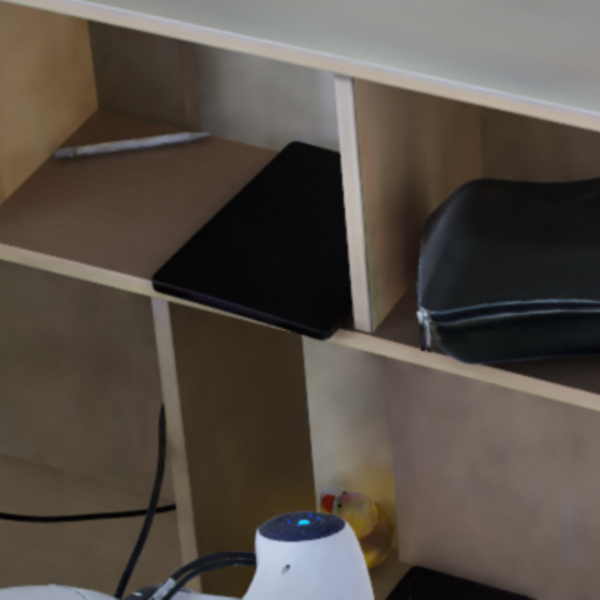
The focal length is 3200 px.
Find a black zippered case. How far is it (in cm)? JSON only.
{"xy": [491, 289], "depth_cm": 258.9}
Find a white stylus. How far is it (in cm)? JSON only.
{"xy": [112, 147], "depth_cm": 293.6}
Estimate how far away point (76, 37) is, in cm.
293.4
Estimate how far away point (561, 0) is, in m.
2.60
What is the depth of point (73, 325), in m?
3.19
